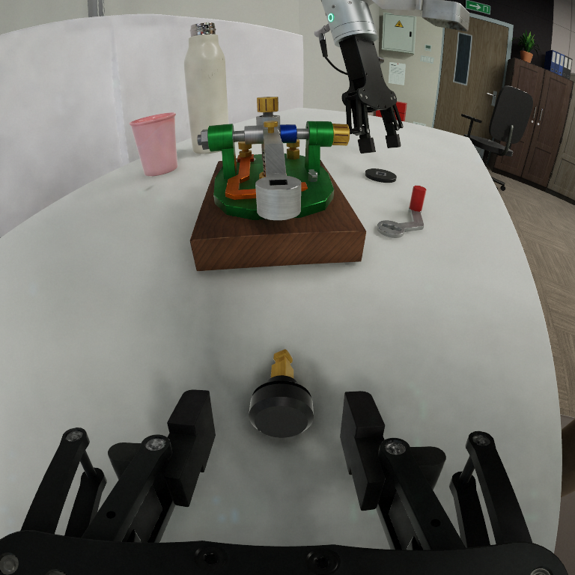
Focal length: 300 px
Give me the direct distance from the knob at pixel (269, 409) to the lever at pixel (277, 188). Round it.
0.10 metres
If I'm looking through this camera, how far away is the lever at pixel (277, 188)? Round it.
0.14 metres
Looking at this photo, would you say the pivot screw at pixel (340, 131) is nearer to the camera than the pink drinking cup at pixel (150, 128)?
Yes
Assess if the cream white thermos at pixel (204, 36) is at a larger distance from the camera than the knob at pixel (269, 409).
Yes
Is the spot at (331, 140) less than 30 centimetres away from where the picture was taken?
Yes
